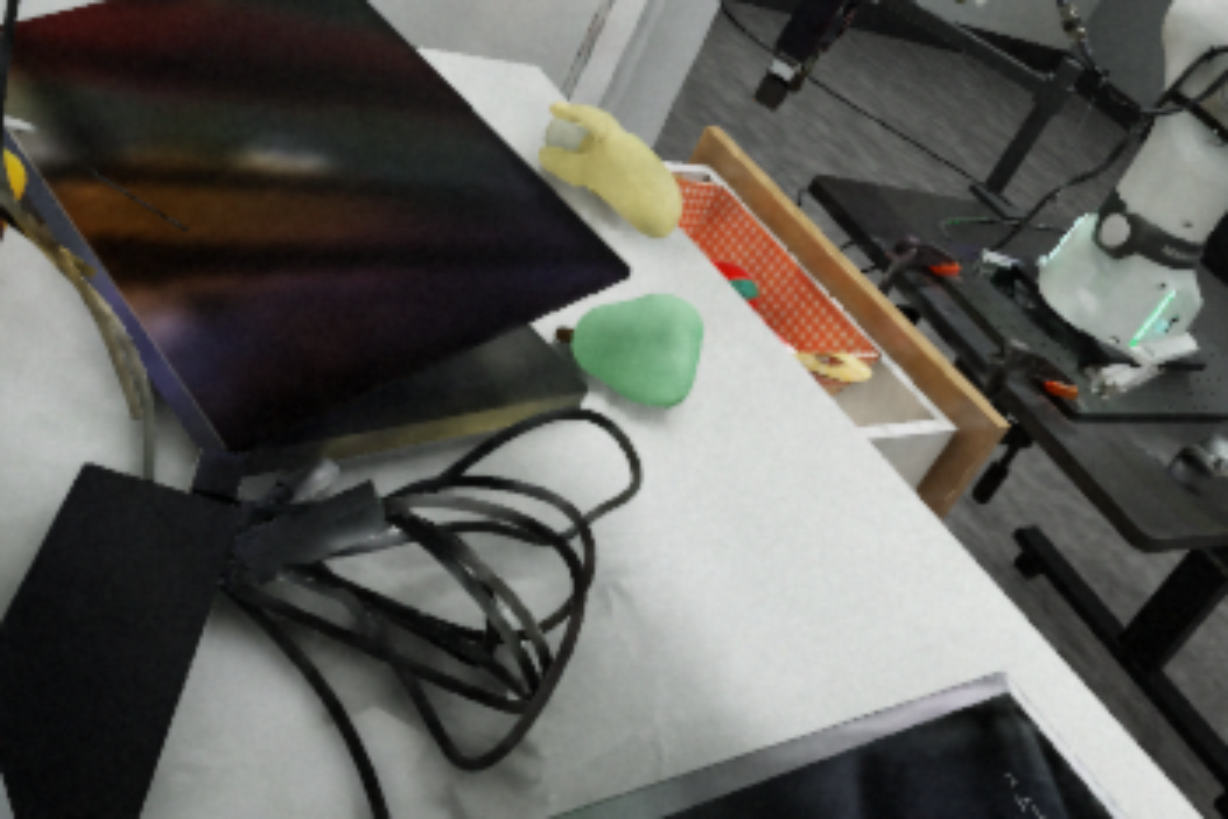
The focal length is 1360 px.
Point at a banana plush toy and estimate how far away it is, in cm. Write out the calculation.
Position in the image: (579, 145)
Endpoints: (549, 123), (681, 211)
Size in pixels = √((681 − 549)² + (211 − 123)²) = 159 px
Actual size ≈ 12.2 cm
Distance = focal length × actual size ÷ size in pixels = 1360 × 12.2 ÷ 159 = 104.4 cm
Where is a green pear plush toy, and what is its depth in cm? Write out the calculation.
Position in the image: (610, 348)
Endpoints: (593, 308), (695, 375)
Size in pixels = √((695 − 593)² + (375 − 308)²) = 122 px
Actual size ≈ 7.6 cm
Distance = focal length × actual size ÷ size in pixels = 1360 × 7.6 ÷ 122 = 84.7 cm
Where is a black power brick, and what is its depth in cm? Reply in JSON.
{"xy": [124, 614], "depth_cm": 51.4}
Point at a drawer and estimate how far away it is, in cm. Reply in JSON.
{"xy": [904, 386], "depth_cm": 119.0}
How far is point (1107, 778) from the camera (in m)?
0.749
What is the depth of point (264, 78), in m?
0.808
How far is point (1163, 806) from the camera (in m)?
0.751
